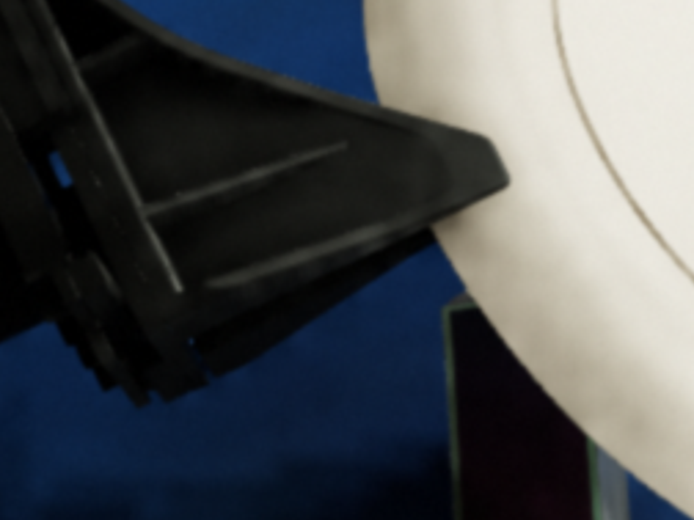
depth reading for point (x=353, y=127) = 120.0 centimetres
estimated 3D distance, point (x=263, y=204) to point (x=353, y=127) = 2.6 centimetres
lens-to-point (x=384, y=199) distance = 119.5 centimetres
measured depth of point (x=527, y=204) = 119.5 centimetres
point (x=450, y=130) z-depth = 119.8 centimetres
